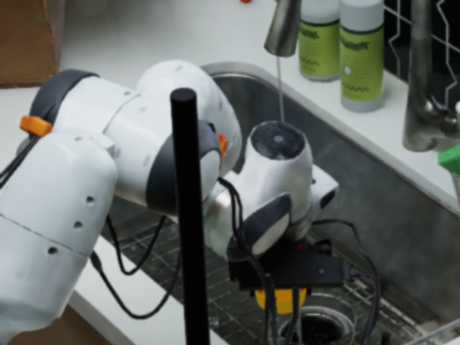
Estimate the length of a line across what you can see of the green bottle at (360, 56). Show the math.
Real size ≈ 6.2 cm
Edges: (340, 56), (384, 56)
Size in pixels = 384 - 340 = 44 px
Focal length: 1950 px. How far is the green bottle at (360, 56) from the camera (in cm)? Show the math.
Distance = focal length · real size / size in pixels = 1950 · 6.2 / 44 = 274.8 cm
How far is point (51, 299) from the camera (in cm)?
198.1
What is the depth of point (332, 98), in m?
2.816
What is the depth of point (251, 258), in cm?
221.8
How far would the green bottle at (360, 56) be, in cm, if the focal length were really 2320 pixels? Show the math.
Distance = focal length · real size / size in pixels = 2320 · 6.2 / 44 = 326.9 cm
